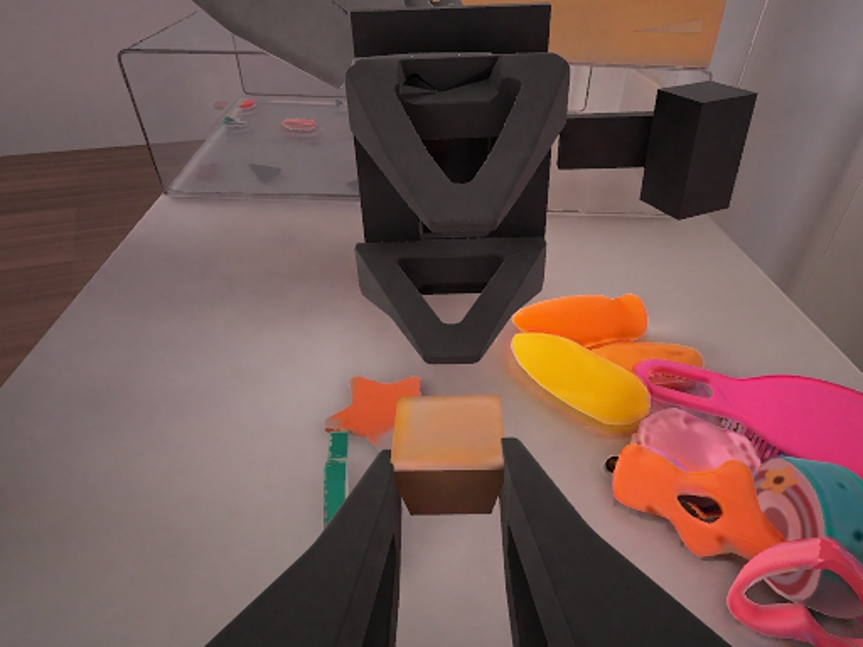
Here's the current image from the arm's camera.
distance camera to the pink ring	219 mm
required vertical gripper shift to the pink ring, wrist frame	down: 123 mm
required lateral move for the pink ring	right
